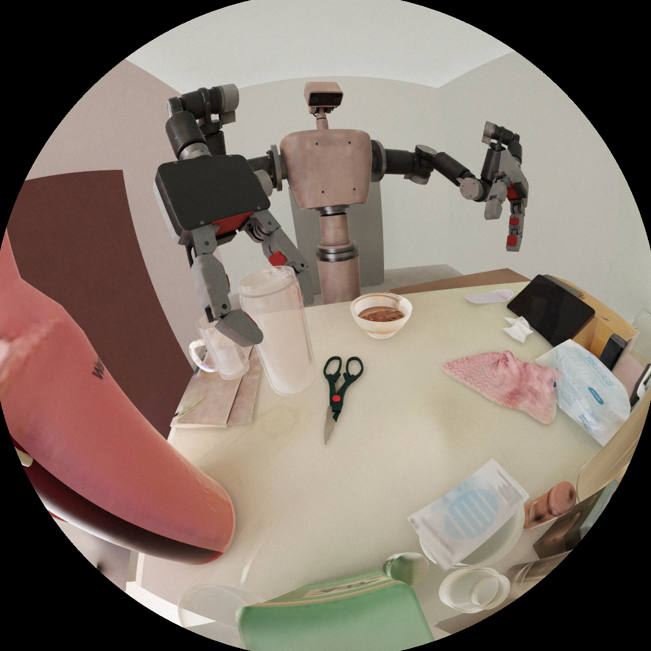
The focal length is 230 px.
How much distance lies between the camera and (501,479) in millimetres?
163

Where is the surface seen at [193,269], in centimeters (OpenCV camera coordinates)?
(-15.7, -6.6, 23.6)

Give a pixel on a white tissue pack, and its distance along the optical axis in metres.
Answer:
(575, 400), 0.228 metres

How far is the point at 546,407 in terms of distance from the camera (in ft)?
0.88

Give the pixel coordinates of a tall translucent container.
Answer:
[274,307]

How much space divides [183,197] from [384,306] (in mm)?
516

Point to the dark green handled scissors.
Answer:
[334, 395]

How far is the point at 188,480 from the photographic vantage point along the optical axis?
17.5 cm

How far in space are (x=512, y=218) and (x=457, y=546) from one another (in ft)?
2.27

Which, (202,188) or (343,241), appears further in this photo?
(343,241)

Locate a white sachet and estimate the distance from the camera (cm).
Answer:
[444, 533], 13.6 cm

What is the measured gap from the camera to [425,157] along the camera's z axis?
636 millimetres

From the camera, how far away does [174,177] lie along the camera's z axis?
19.7 cm

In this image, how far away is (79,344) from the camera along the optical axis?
96mm

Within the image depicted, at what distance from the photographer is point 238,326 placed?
24.0cm

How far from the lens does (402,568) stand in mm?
117

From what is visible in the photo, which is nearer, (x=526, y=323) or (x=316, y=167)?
(x=526, y=323)

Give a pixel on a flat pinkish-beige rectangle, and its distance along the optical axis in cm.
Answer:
[214, 405], 40.1 cm

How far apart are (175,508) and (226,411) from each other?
257 mm

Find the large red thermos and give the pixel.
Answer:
[138, 494]

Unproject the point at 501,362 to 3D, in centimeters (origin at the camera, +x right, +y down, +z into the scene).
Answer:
(35.3, 7.5, 36.5)

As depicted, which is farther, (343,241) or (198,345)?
(343,241)
